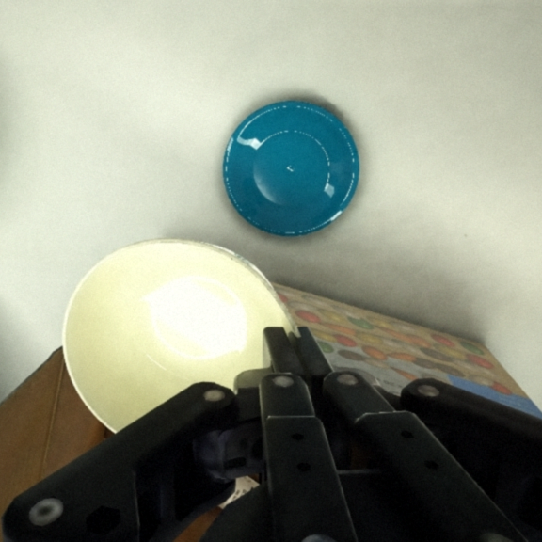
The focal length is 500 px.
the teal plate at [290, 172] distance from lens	0.374m.
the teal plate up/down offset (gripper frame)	Up: 0.042m.
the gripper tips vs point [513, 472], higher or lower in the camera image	Higher.
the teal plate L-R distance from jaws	Right: 0.041m.
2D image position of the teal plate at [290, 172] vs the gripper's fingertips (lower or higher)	Higher.
